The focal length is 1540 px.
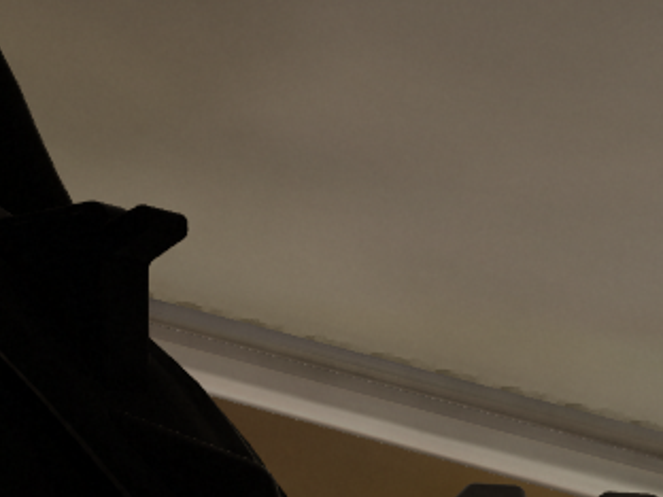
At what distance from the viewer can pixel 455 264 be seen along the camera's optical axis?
0.526 meters

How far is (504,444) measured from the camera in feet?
2.142

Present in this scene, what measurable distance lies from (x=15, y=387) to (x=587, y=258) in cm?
34.6

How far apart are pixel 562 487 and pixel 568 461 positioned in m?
0.040

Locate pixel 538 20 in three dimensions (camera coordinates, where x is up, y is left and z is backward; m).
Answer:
(0.054, -0.049, -0.365)

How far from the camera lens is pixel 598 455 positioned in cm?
62.5

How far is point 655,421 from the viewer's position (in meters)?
0.608

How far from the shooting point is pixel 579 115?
400 millimetres

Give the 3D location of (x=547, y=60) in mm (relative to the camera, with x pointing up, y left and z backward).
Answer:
(46, -53, -381)

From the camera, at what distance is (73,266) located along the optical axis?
0.553 feet

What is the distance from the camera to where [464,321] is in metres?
0.577

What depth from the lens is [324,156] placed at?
0.481m

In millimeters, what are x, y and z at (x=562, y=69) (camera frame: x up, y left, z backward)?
(44, -57, -382)

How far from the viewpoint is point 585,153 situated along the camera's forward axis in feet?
1.373
